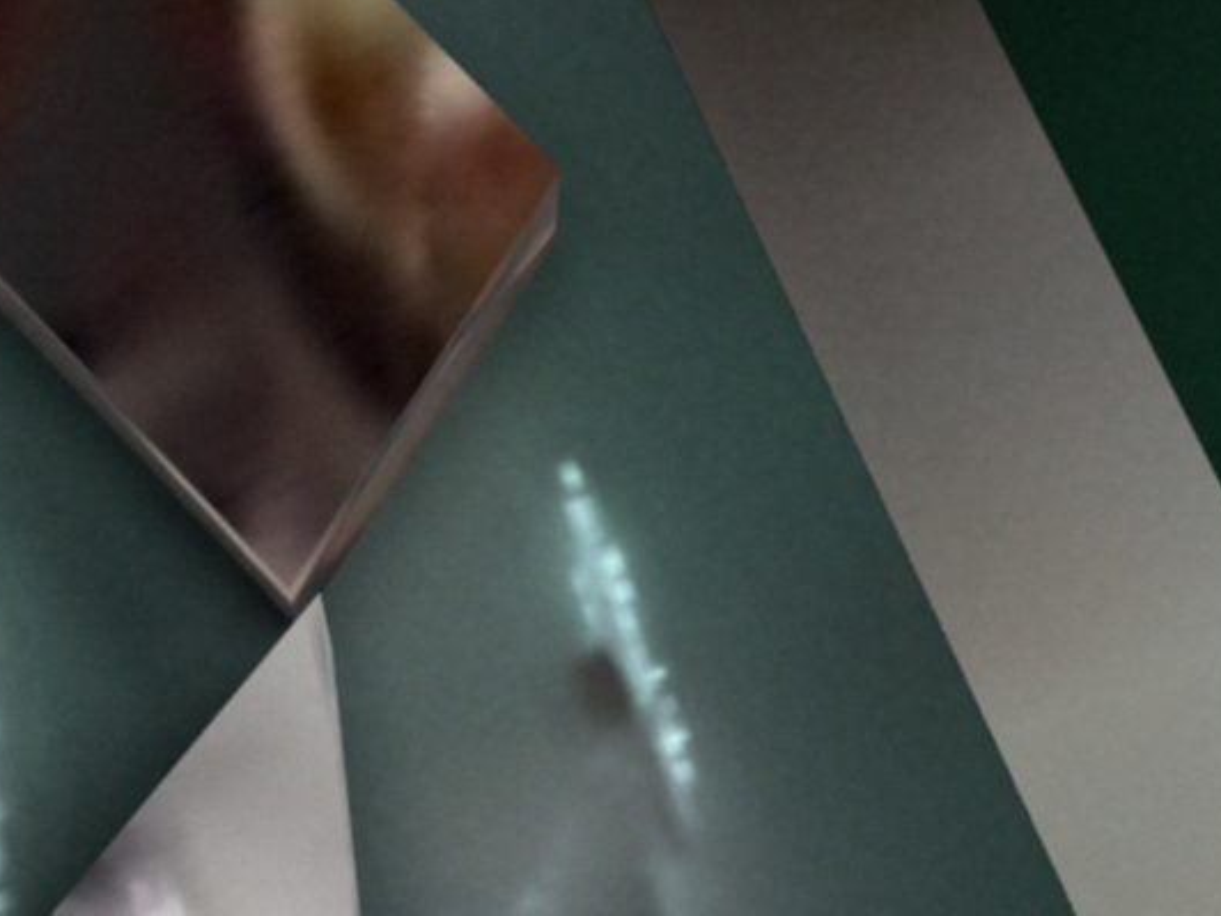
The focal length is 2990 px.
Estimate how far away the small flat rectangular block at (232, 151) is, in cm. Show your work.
Real size ≈ 6.6 cm
Opposite edges: (31, 341), (394, 0)
Size in the image = √((394 − 31)² + (341 − 0)²) = 498 px
Depth = focal length × real size ÷ size in the image = 2990 × 6.6 ÷ 498 = 39.6 cm
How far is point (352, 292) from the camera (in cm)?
38.8
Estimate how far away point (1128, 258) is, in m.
0.424
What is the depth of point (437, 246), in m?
0.390
